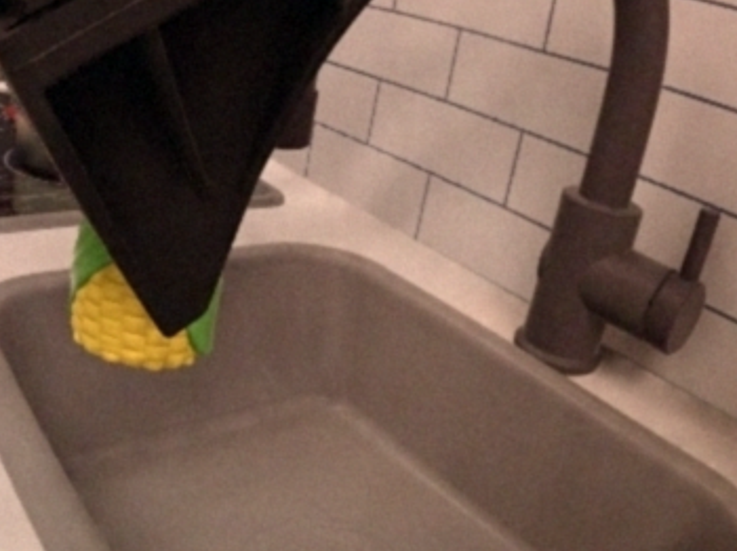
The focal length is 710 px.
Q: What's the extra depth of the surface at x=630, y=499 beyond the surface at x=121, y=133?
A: approx. 9.2cm
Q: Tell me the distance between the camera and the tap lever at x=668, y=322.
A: approx. 22.5cm
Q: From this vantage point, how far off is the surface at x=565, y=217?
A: approx. 25.1cm
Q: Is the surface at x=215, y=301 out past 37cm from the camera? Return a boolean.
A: false
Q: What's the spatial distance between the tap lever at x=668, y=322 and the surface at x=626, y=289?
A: approx. 2.0cm
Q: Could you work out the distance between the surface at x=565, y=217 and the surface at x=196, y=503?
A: approx. 17.3cm
